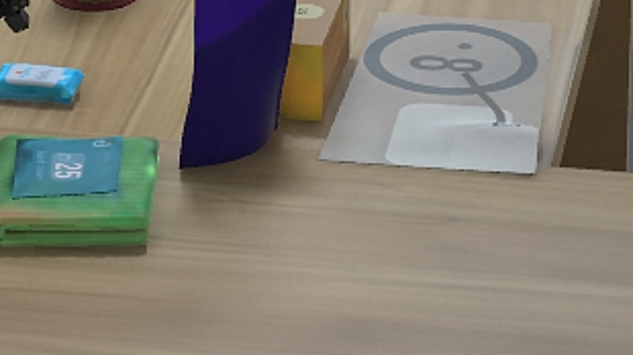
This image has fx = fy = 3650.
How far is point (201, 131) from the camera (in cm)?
333.2
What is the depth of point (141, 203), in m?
3.224
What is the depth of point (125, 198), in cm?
323.4
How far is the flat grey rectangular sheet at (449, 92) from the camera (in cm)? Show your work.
Actual size ≈ 18.3 cm
Edges: (349, 86), (542, 99)
Size in the image = √((542 − 349)² + (99 − 86)²) = 193 px
Depth = focal length × actual size / size in the image = 3650 × 18.3 / 193 = 346.1 cm
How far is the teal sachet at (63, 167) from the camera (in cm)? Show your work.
Actual size ≈ 9.6 cm
Edges: (14, 169), (120, 166)
Size in the image = √((120 − 14)² + (169 − 166)²) = 106 px
Depth = focal length × actual size / size in the image = 3650 × 9.6 / 106 = 330.6 cm
